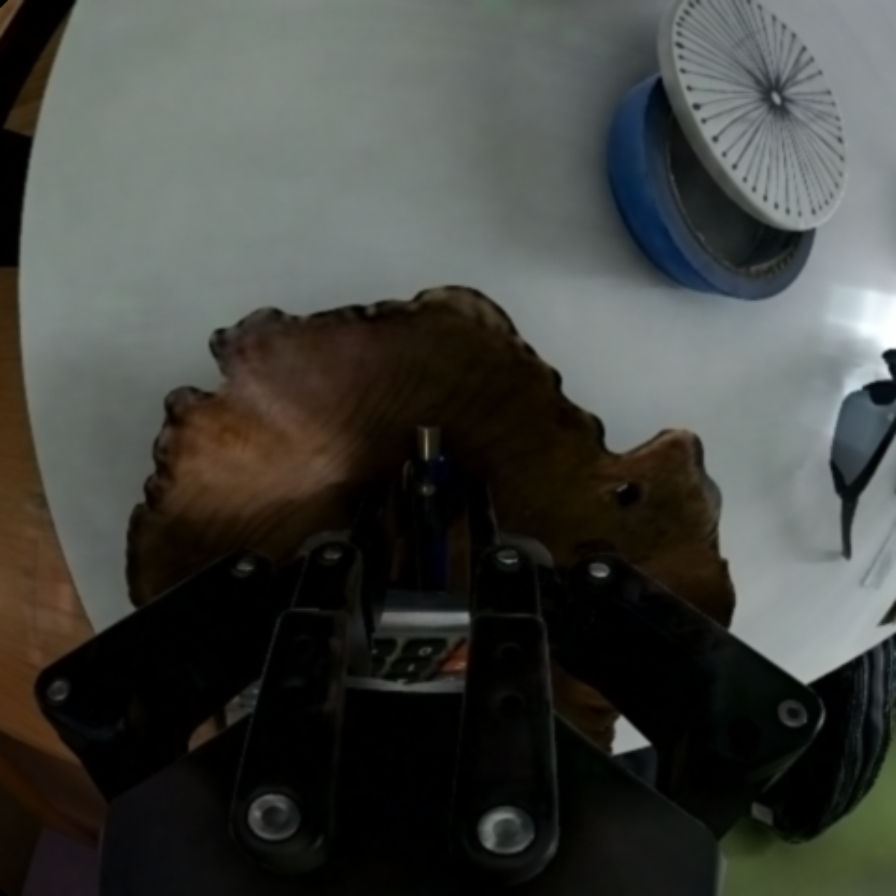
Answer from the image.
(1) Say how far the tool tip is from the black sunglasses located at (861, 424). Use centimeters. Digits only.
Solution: 24.1
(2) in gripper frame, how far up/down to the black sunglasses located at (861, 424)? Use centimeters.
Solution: up: 1.7
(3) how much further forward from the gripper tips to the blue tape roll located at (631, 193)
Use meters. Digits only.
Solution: 0.027
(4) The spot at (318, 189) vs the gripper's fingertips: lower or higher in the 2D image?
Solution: Higher.
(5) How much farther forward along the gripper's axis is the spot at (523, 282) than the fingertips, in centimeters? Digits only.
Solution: 3.6
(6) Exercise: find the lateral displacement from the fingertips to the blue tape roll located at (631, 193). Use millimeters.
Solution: right: 67
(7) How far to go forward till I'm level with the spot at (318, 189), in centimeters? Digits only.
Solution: 2.7
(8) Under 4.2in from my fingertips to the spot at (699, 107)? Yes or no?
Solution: No.
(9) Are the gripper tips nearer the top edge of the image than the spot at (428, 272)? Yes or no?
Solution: No.
